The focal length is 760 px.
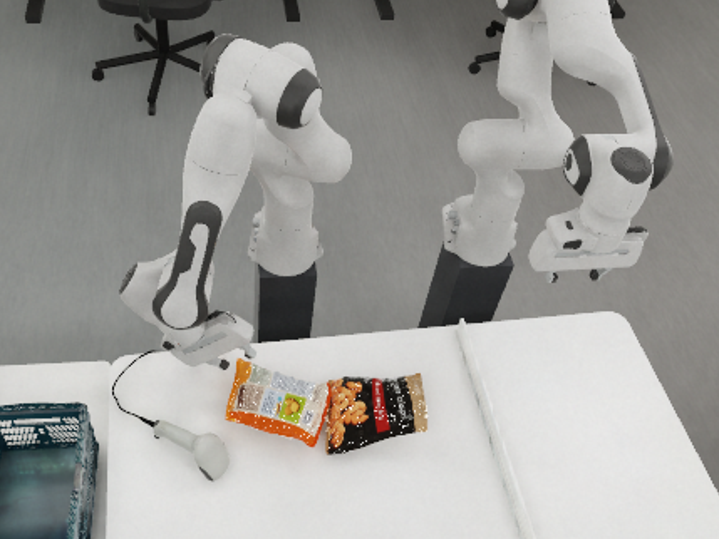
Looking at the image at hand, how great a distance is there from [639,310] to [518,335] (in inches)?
50.76

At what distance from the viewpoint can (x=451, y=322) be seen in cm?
207.5

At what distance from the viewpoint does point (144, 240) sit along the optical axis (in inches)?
111.75

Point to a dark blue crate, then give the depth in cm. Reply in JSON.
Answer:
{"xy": [41, 509], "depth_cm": 141.3}

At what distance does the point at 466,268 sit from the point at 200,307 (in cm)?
80.1

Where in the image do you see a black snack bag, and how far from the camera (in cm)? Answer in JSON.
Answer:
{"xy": [364, 419], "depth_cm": 152.4}

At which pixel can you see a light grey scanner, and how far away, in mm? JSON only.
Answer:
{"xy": [206, 447], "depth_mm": 1413}

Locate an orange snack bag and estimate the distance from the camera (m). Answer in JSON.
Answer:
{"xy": [260, 390], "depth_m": 1.522}

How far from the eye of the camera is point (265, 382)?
153.9 centimetres

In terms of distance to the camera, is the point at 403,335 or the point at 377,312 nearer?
the point at 403,335

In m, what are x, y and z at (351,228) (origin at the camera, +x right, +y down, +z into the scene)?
(-0.034, -0.162, 2.998)

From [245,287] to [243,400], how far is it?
1261 millimetres

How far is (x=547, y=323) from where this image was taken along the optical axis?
181.3cm

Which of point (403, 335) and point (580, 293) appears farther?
point (580, 293)

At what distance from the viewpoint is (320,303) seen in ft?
8.964

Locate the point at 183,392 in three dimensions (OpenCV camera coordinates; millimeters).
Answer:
(-370, 259, 1573)

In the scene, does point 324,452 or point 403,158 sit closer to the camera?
point 324,452

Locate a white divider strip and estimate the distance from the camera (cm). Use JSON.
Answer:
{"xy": [488, 410], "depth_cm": 159.5}

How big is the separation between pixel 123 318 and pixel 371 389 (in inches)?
52.40

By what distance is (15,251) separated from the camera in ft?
8.961

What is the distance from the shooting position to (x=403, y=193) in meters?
3.164

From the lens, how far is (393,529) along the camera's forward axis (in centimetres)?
143.5
